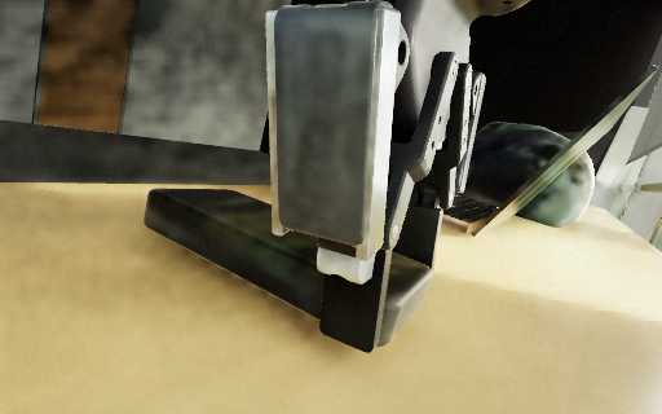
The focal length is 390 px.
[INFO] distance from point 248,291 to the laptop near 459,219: 13 inches
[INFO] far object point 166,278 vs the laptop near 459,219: the laptop near 459,219
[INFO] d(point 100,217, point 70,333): 4 inches
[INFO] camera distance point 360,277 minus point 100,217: -4 inches
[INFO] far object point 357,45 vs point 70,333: point 70,333
